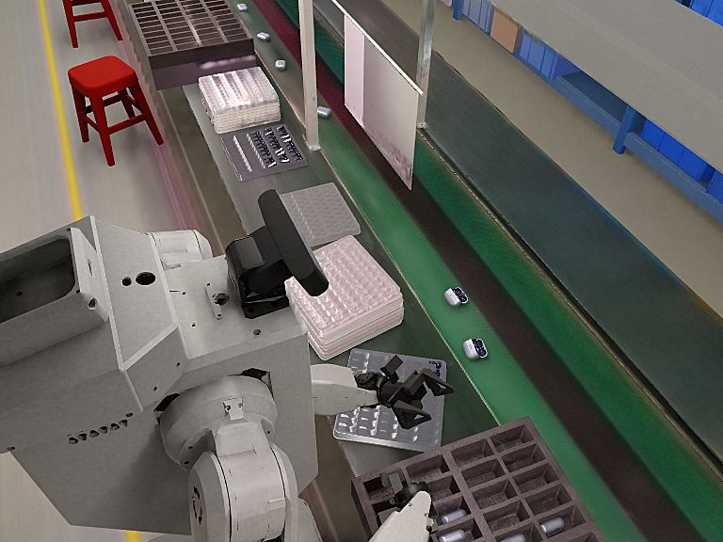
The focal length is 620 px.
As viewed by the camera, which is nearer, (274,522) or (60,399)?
(60,399)

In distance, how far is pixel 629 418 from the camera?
5.056 feet

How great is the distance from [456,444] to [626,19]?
1.067 m

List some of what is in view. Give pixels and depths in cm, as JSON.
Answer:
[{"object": "stacked trays", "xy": [331, 336], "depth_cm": 159.1}]

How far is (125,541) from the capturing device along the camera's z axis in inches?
81.15

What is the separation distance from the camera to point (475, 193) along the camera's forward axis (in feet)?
7.045

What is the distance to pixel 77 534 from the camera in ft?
6.812

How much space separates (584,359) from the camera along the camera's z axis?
1663 millimetres

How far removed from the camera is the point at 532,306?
5.883 feet

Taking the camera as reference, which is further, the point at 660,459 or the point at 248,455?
the point at 660,459

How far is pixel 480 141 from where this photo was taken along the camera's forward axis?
2.369 metres

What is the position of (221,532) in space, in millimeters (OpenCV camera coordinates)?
(-160, 300, 711)

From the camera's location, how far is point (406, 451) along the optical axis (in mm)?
1467

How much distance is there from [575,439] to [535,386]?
0.548 feet

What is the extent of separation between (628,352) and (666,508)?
433 mm

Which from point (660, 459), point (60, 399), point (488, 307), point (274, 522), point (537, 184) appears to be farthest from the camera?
point (537, 184)

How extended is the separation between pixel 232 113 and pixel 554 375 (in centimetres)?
150.6

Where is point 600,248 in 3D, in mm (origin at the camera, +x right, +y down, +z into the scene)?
(756, -70, 1964)
